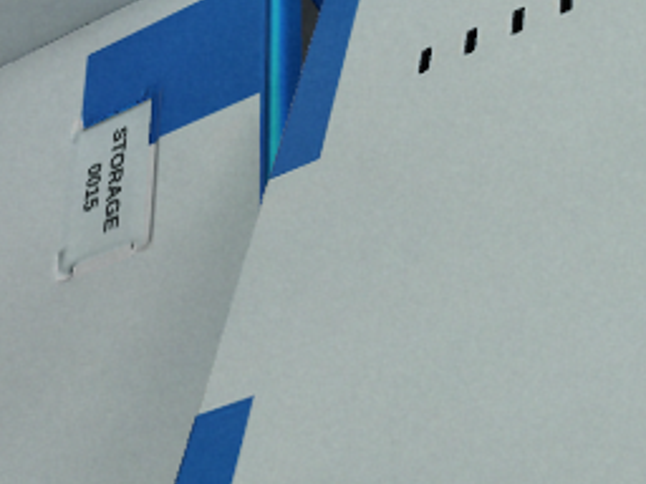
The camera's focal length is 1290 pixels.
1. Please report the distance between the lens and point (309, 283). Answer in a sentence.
Point (309, 283) appears at a camera distance of 10.8 inches.
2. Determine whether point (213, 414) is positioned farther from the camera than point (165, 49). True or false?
False.
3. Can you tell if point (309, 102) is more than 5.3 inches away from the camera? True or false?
True.
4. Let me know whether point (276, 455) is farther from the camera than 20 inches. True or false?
False.
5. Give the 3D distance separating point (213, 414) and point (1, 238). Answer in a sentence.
The direct distance between point (213, 414) and point (1, 238) works out to 7.9 inches.
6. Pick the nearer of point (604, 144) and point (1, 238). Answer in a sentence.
In this photo, of point (604, 144) and point (1, 238), the one closer to the camera is point (604, 144).
